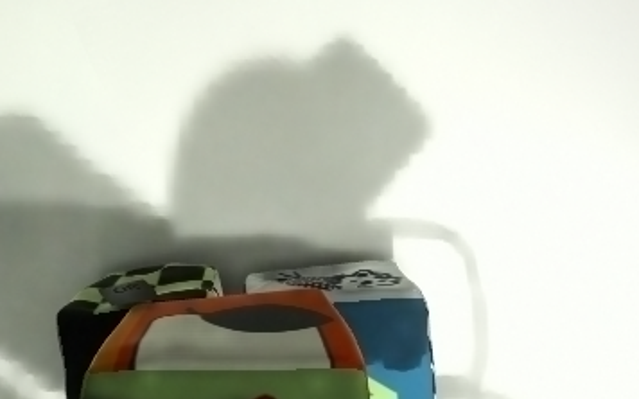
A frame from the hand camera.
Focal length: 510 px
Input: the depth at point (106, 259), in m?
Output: 0.283
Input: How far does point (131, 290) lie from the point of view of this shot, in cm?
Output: 19.8
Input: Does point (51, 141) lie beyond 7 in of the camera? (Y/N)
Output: Y
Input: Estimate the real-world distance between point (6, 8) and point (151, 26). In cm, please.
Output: 8.4
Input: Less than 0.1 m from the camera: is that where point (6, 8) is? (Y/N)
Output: N
